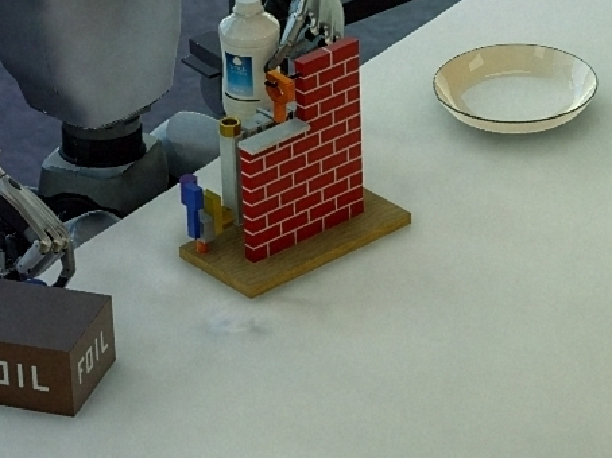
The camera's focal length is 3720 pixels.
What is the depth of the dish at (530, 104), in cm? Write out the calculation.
Actual size: about 18.2 cm
Opposite edges: (432, 88), (596, 88)
Size in the image = 596 - 432 = 164 px
Distance = focal length * actual size / size in the image = 3720 * 18.2 / 164 = 412.8 cm
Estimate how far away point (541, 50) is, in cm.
419.4
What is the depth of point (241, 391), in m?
3.640
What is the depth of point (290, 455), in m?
3.540
